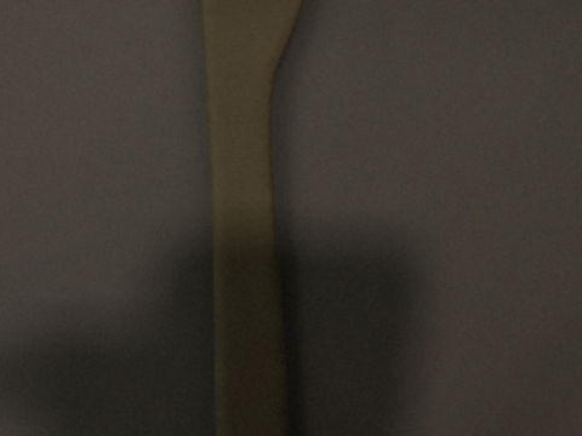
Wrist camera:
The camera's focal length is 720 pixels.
Input: Judge whether the cream knife at x=245, y=202 lies more than 200 millimetres away from the camera. Reply YES or NO.
Output: NO
Input: Can you tell how far pixel x=257, y=389 is from the camera, in mm?
Output: Pixel x=257, y=389 sits about 122 millimetres away.
Input: From where this photo was taken, how far away is pixel x=292, y=18, in mm?
Output: 101 millimetres or so.
Input: What's the camera's distance to pixel x=274, y=417, in mm?
Output: Close to 124 millimetres.
Input: In the actual world, the cream knife at x=245, y=202 is how far from pixel x=268, y=320, in mm?
Output: That's roughly 21 millimetres.
